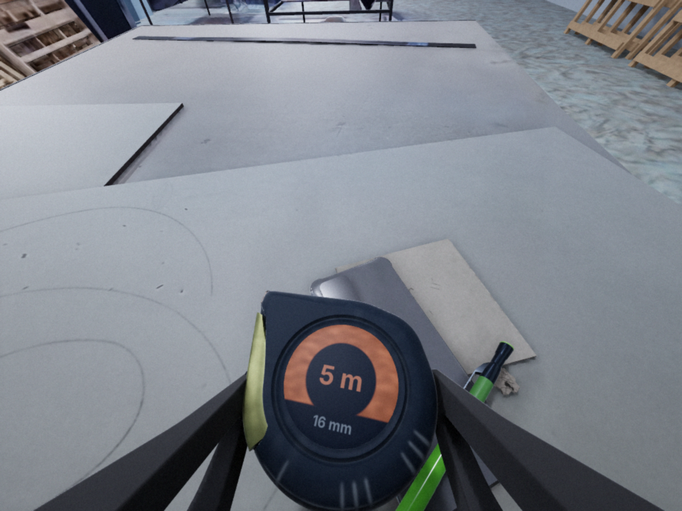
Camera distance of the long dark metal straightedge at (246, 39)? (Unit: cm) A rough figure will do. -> 78 cm
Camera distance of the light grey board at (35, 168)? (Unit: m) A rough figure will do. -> 0.37 m
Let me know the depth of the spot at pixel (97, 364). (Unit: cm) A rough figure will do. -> 19 cm
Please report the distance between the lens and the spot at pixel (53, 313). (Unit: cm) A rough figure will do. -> 22 cm
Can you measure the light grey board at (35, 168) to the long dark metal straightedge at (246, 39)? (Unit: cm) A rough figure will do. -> 69 cm
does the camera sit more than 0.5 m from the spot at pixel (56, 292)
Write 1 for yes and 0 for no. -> 0
